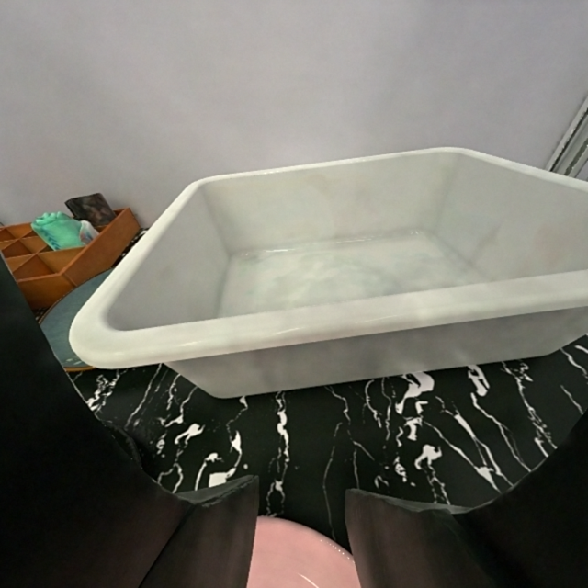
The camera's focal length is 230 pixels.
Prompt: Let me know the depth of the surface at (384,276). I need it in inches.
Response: 12.6

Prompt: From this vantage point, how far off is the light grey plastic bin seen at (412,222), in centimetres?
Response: 38.8

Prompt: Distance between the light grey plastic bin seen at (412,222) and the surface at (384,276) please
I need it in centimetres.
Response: 13.9

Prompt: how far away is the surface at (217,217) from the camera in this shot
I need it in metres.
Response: 0.345

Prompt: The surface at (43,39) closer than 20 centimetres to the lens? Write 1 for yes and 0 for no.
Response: 0

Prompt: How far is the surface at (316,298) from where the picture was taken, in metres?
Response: 0.300

